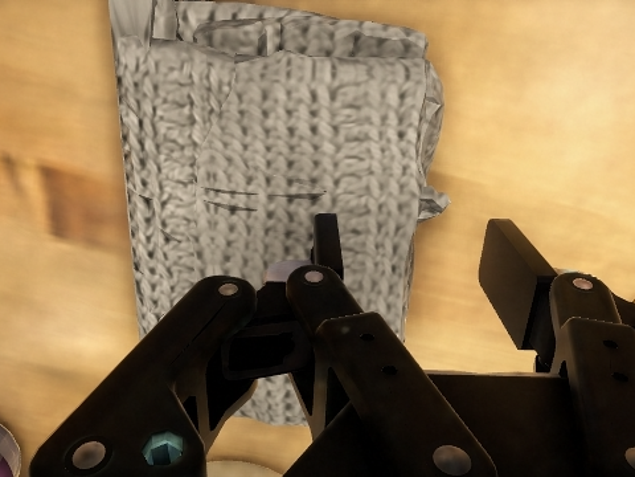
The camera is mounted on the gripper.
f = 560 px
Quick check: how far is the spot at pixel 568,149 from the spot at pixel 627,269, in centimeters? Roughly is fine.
5 cm
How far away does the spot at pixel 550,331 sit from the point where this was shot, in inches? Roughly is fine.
5 in
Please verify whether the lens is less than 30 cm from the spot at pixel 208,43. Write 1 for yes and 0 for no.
1
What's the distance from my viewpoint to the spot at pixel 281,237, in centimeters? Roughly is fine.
18 cm
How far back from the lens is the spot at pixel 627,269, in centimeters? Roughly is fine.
20 cm
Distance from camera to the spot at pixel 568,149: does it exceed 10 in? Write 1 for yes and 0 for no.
0
